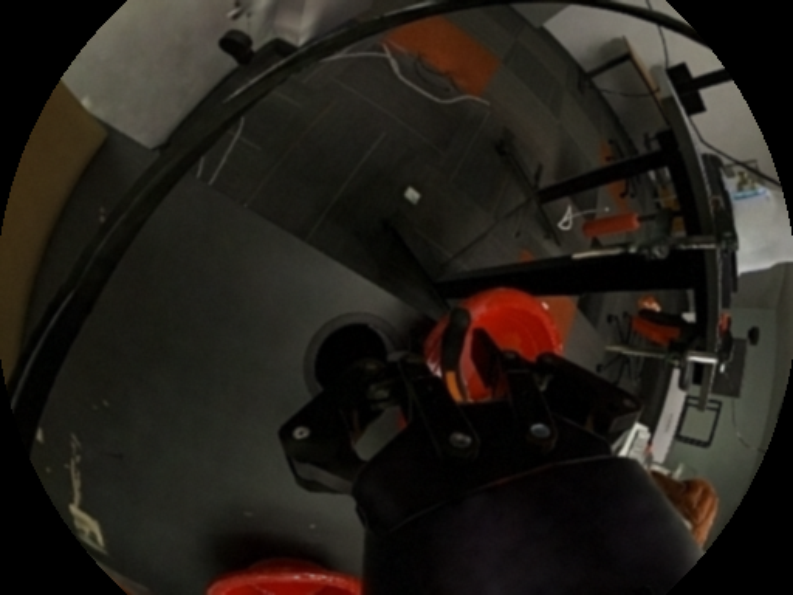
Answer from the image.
alignment offset from the tool axis to the surface at 259,329 ... 13.0 cm left, 0.2 cm up
alignment offset from the tool axis to the surface at 308,313 ... 9.5 cm left, 0.8 cm up
alignment offset from the tool axis to the surface at 333,358 ... 10.2 cm left, 7.5 cm down
the surface at 259,329 offset from fingertips along pointing direction ... 1.2 cm
the surface at 308,313 approach depth from the gripper tips ... 2.8 cm
the surface at 333,358 along-axis offset from fingertips ... 11.1 cm
